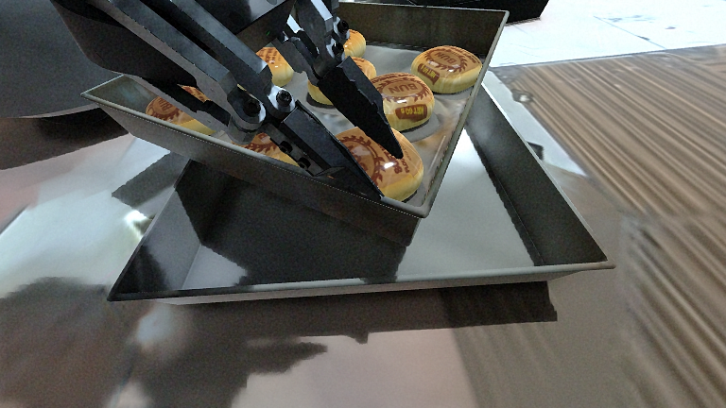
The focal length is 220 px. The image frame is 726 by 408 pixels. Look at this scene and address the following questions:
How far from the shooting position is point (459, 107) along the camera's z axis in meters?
0.29

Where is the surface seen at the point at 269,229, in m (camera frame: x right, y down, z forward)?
(-0.115, 0.031, 0.275)

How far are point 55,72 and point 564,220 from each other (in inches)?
26.79

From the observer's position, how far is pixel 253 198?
1.000 ft

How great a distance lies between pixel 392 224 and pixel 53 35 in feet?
1.71

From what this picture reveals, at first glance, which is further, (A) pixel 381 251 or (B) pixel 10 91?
(B) pixel 10 91

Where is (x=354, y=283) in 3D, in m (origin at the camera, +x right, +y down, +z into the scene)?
(-0.006, 0.062, 0.173)

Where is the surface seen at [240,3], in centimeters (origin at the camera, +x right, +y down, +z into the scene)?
(-4.4, -7.3, 8.1)

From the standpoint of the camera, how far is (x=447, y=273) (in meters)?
0.17

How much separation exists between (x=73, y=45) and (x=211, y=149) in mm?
338

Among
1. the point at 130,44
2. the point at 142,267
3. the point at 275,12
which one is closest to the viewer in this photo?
the point at 130,44

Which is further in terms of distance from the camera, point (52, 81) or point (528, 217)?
point (52, 81)

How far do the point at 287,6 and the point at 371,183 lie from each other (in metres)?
0.09

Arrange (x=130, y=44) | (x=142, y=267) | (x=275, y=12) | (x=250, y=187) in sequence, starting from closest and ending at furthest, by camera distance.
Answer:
1. (x=130, y=44)
2. (x=275, y=12)
3. (x=142, y=267)
4. (x=250, y=187)

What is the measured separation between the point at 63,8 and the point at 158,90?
0.03 metres

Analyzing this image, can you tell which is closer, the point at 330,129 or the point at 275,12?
the point at 275,12

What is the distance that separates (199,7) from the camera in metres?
0.07

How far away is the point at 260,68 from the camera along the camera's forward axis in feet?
0.25

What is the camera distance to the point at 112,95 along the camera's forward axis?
0.27m

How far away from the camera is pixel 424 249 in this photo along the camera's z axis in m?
0.25

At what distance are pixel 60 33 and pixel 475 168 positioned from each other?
601mm

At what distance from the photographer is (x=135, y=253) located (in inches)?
7.80

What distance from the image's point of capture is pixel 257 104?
0.254 ft
